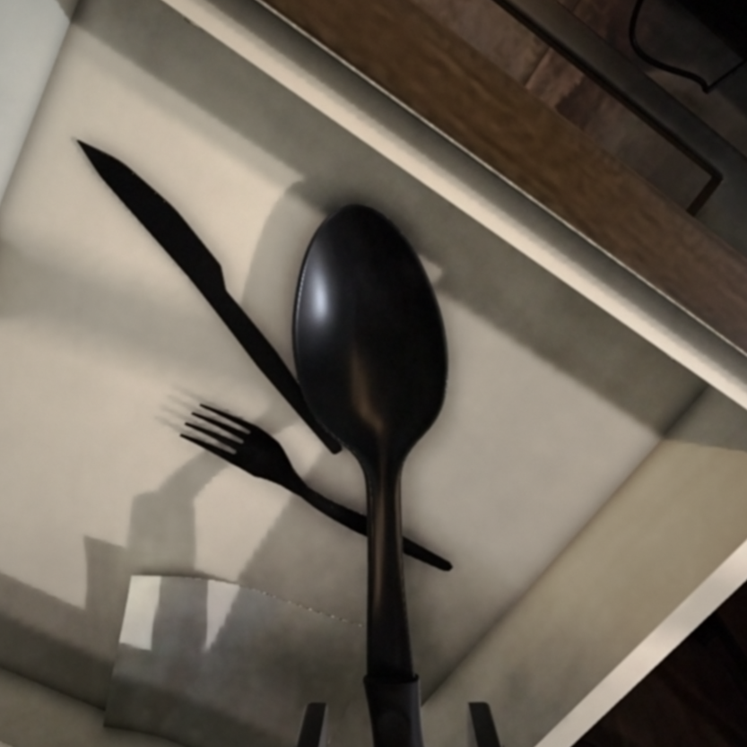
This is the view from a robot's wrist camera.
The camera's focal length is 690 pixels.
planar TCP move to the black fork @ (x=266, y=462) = Left: 61 mm, up: 65 mm.
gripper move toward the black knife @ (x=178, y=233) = Left: 88 mm, up: 163 mm, forward: 89 mm.
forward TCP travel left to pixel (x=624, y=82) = 42 mm.
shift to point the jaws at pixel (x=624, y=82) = Right: 75 mm, up: 202 mm.
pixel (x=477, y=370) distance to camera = 308 mm.
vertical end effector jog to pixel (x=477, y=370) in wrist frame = Up: 108 mm.
